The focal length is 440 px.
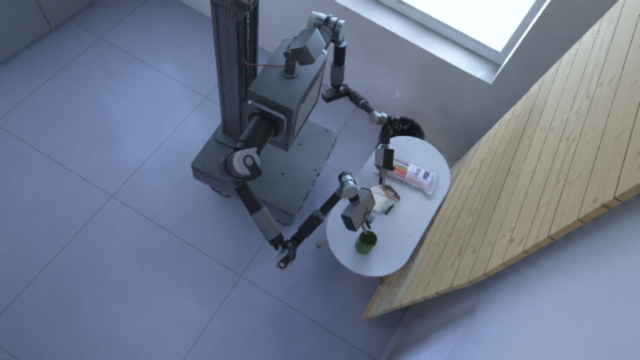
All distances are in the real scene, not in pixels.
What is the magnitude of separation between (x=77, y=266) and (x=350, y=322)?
1342 mm

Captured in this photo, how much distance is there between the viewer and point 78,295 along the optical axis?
6.742 ft

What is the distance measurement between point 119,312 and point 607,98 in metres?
2.057

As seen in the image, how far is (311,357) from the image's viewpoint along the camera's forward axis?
2069mm

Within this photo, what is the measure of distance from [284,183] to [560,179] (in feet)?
4.100

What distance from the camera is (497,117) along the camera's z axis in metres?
2.309

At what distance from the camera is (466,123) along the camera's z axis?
2.457m

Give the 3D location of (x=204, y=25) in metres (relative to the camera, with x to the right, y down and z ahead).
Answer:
(-0.771, -1.032, 2.952)

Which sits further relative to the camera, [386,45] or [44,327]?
[386,45]

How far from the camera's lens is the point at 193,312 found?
6.858ft

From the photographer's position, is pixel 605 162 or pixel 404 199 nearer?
pixel 605 162

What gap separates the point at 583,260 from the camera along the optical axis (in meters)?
0.841

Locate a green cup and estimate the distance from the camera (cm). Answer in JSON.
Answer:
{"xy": [360, 248], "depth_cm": 185.2}

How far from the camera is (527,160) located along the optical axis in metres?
1.360

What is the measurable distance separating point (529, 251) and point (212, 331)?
153.6cm

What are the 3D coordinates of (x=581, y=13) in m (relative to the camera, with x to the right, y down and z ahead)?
(1.014, -0.646, 1.714)

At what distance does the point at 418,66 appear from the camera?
7.678 feet

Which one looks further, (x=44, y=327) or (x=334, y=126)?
(x=334, y=126)
